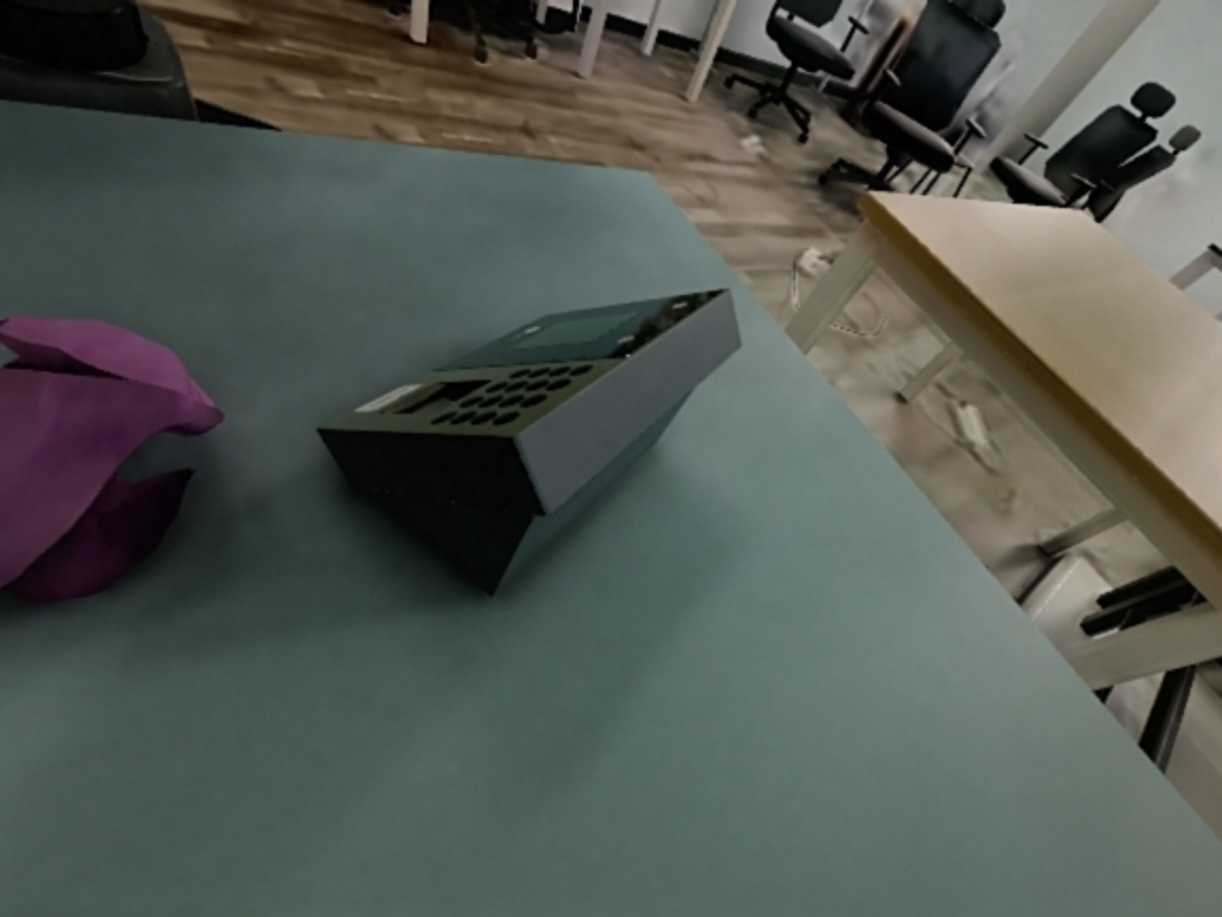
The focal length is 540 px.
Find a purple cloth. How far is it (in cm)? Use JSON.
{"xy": [32, 502], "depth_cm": 16.3}
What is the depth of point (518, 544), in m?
0.203
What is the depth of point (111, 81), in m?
0.357
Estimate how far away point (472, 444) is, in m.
0.173
